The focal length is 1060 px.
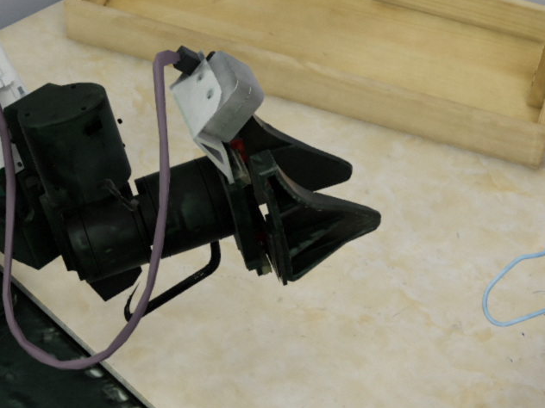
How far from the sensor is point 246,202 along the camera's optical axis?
0.68 m

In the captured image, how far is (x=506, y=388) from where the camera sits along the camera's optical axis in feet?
3.15

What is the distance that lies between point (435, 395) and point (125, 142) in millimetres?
440

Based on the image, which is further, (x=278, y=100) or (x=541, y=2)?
(x=541, y=2)

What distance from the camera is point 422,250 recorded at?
1071 millimetres

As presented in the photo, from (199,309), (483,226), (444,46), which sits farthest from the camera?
(444,46)

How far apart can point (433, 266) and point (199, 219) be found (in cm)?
42.1

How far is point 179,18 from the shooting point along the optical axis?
51.29 inches

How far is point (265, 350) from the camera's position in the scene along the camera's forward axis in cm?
97.5

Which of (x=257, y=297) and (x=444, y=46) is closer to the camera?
(x=257, y=297)

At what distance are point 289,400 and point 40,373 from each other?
22.3 cm

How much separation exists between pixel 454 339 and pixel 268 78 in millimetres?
385

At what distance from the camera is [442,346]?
38.96 inches

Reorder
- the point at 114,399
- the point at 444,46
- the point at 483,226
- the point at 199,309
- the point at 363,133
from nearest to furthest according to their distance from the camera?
1. the point at 114,399
2. the point at 199,309
3. the point at 483,226
4. the point at 363,133
5. the point at 444,46

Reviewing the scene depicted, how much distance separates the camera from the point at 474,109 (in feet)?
3.76

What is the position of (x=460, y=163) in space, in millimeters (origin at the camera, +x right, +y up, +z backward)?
(207, 44, -1163)

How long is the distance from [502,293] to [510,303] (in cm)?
1.4

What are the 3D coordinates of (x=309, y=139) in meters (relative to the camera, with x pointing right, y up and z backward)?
(0.041, 0.071, -1.175)

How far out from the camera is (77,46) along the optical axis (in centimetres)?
126.4

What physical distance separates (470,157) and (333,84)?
0.566ft

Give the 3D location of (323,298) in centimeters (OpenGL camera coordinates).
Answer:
(4.9, -9.1, -102.1)

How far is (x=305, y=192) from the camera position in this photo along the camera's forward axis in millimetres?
700
